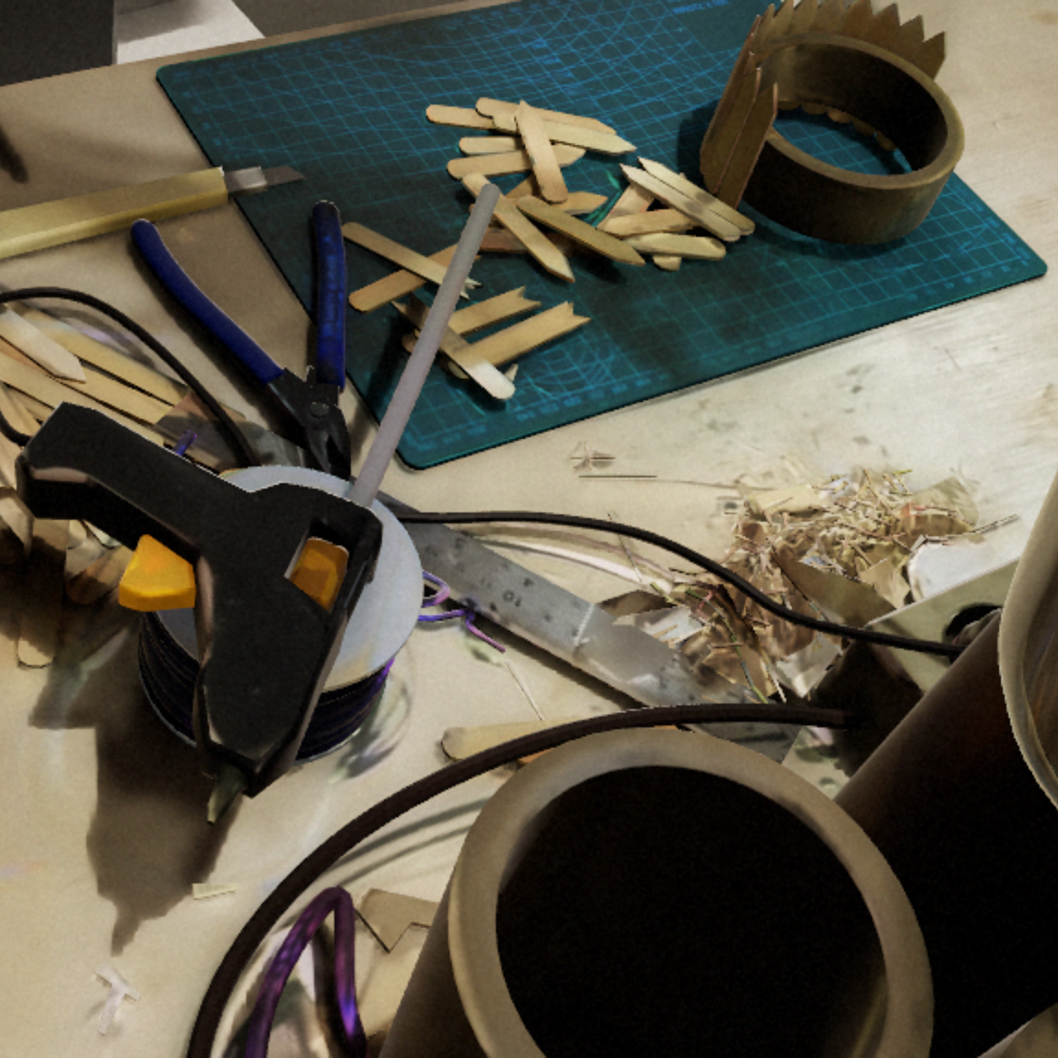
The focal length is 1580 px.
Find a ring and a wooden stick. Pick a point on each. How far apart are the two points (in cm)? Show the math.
Ring: at (875, 90), depth: about 66.8 cm
Wooden stick: at (605, 241), depth: about 60.8 cm
Gap across the image: about 14.5 cm
Depth gap = 66.8 - 60.8 = 6.0 cm
Distance = sqrt(gap across the image^2 + depth gap^2) = sqrt(14.5^2 + 6.0^2) = 15.7 cm
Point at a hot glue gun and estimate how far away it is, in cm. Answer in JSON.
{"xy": [294, 548], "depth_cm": 43.0}
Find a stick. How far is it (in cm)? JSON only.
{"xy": [37, 625], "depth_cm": 48.0}
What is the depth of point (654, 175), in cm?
64.5
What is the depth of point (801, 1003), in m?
0.343
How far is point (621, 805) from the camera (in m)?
0.339
